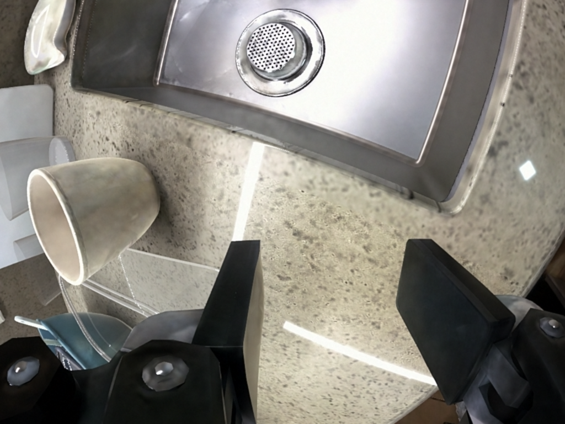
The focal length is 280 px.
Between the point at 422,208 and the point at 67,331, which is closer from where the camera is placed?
the point at 422,208

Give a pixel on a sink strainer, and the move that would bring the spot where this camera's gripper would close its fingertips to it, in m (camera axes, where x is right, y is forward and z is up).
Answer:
(295,51), offset (0.000, 0.193, 0.188)

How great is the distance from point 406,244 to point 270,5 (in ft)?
1.11

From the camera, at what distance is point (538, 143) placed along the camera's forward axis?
0.366 ft

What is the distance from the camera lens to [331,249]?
18.6 cm

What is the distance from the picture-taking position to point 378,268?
6.98 inches

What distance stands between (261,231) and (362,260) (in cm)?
7.4

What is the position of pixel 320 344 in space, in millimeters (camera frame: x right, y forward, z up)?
(33, 220, -115)

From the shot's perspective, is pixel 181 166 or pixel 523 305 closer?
pixel 523 305

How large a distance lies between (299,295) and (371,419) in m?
0.19

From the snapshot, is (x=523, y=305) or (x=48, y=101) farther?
(x=48, y=101)

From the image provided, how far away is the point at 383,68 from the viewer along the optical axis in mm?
259

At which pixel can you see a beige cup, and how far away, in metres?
[86,229], 0.145 metres

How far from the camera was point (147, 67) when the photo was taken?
32.9cm

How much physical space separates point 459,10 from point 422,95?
114mm

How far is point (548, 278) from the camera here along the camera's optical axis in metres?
0.76

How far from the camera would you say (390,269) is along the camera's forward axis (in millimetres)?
175

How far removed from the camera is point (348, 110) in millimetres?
288

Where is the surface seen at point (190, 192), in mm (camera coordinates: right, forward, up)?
(-74, 213, 15)
